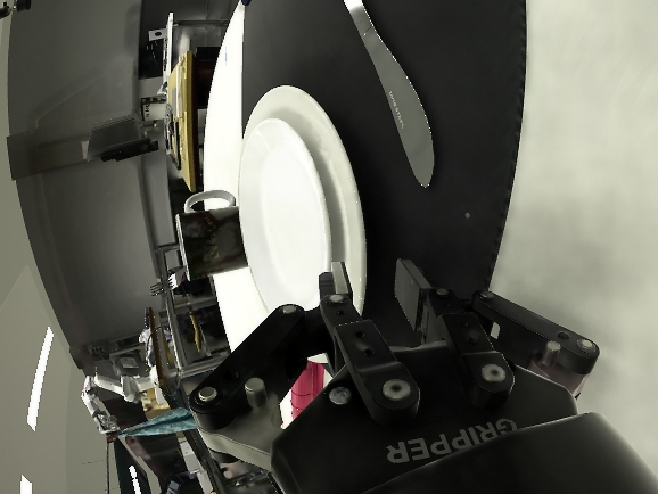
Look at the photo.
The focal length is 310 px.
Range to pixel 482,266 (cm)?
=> 13.4
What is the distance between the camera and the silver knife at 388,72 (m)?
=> 0.152
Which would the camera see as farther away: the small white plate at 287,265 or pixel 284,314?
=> small white plate at 287,265
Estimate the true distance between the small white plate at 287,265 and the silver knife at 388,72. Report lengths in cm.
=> 19.7
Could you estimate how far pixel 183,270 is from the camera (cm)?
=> 40.1
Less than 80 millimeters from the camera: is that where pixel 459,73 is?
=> no
